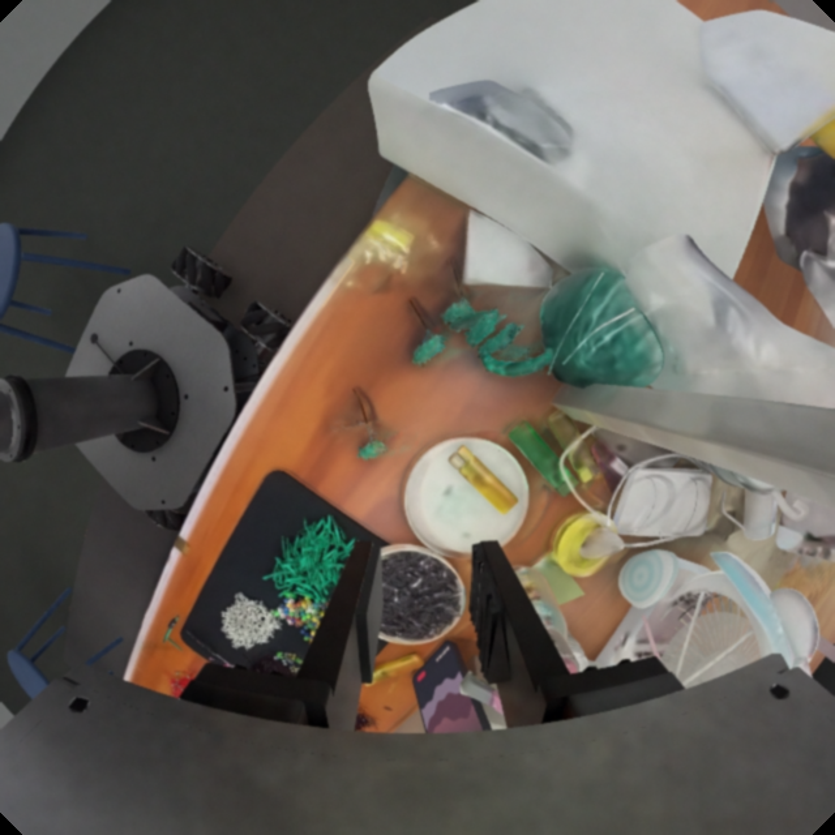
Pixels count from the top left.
hand lateral shift for the white round dish at (429, 499) (inches): right 0.3
L/R of the green tubes at (335, 540) w.r.t. gripper: left
the spot at (746, 608) horizontal offset from tool tip (inches): right 10.8
left/right shift for the black work mat at (288, 501) (inches): left 5.1
the yellow spool at (592, 549) side-to-side offset from the gripper axis (inches): right 6.8
fingertip offset to the spot at (441, 676) (inches): right 0.9, down 9.2 and forward 7.5
end effector tip to the spot at (732, 149) distance (inches): 16.1
